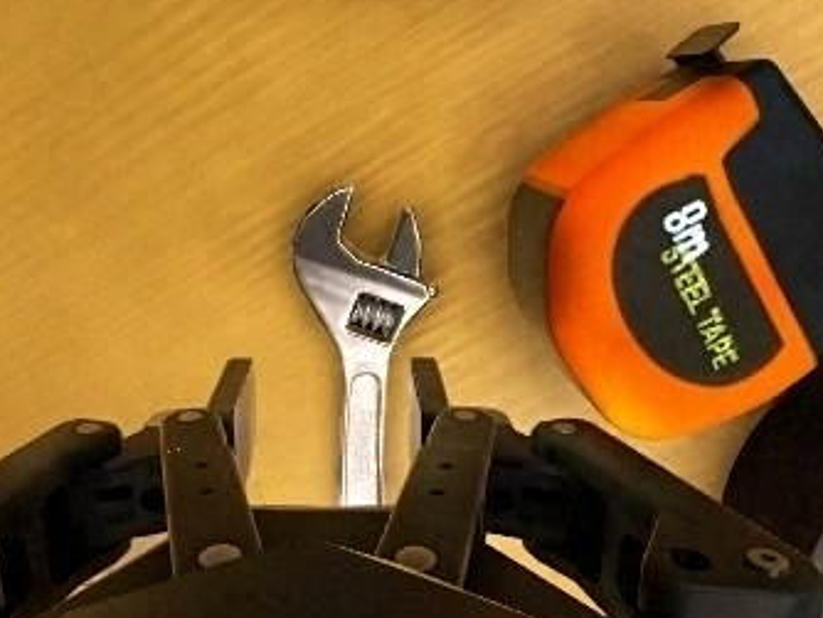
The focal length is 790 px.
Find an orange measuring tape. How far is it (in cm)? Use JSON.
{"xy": [681, 301], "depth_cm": 18.7}
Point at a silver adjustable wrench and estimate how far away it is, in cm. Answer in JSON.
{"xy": [333, 281], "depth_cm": 22.8}
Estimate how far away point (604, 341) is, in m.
0.189
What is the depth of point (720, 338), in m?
0.190
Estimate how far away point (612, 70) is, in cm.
21.8
